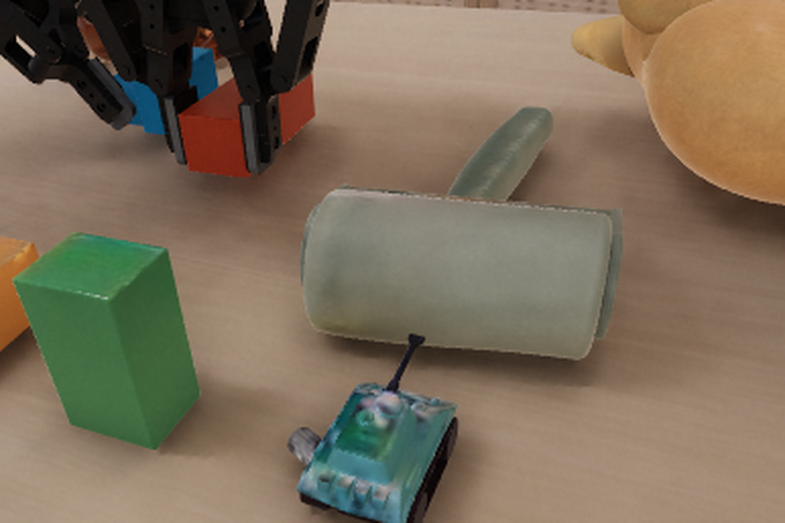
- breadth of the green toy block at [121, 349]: 4.9 cm
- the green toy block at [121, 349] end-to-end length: 7.6 cm
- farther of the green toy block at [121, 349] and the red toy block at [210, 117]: the red toy block
